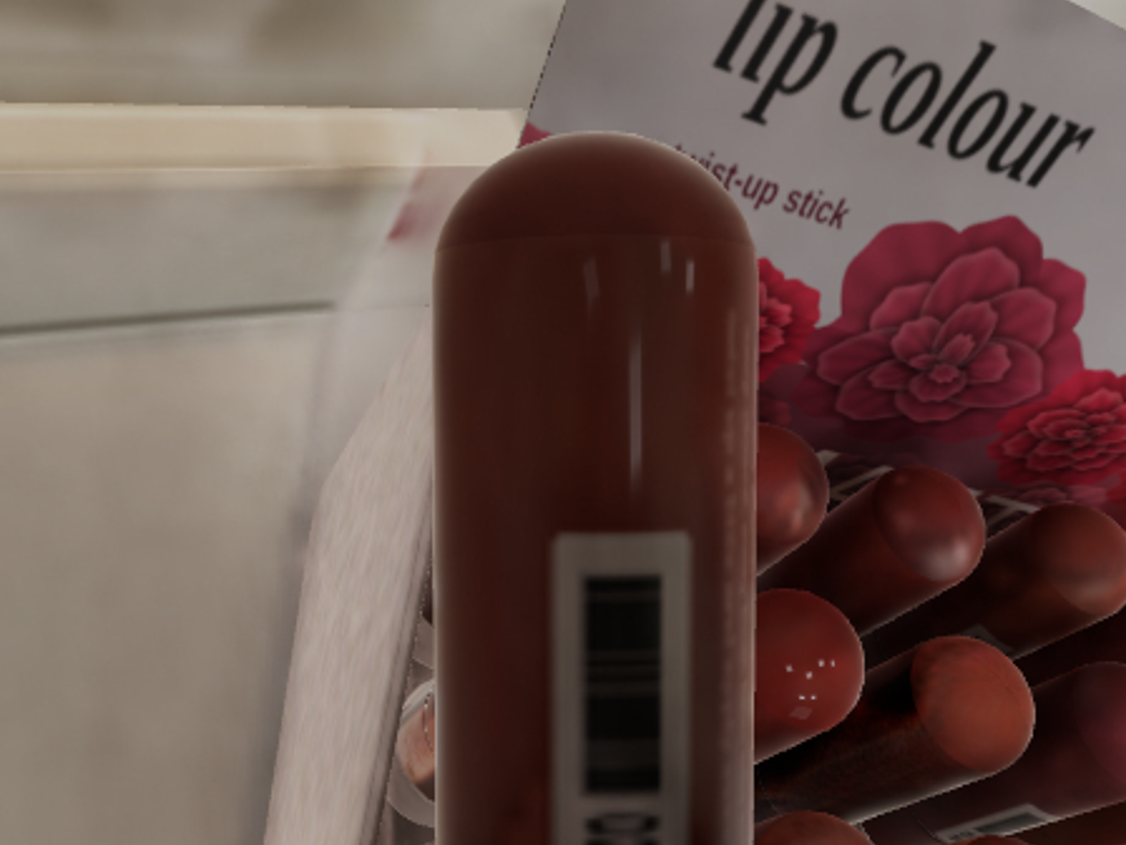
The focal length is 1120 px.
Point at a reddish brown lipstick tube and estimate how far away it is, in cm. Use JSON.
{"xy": [596, 624], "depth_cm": 6.6}
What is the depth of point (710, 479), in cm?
6.7
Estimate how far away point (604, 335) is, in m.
0.065
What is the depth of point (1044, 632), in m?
0.200
